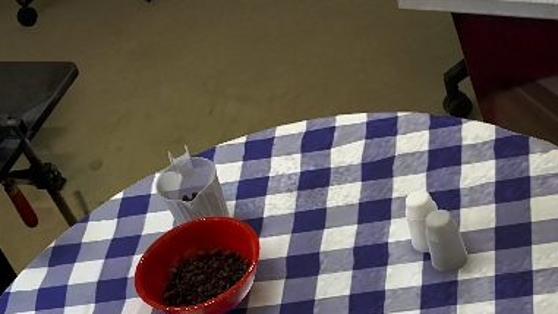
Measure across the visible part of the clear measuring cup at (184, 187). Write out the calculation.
Real size ≈ 8.1 cm
Edge pixels: (158, 195), (218, 178)
Size in the image = √((218 - 158)² + (195 - 178)²) = 62 px
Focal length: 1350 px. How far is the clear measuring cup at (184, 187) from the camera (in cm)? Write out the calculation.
Distance from the camera = focal length · real size / size in the image = 1350 · 8.1 / 62 = 176.4 cm
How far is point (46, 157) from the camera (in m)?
3.359
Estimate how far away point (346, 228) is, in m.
1.708
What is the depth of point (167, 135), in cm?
326.8
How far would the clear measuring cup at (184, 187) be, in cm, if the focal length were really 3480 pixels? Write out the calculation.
Distance from the camera = focal length · real size / size in the image = 3480 · 8.1 / 62 = 454.6 cm
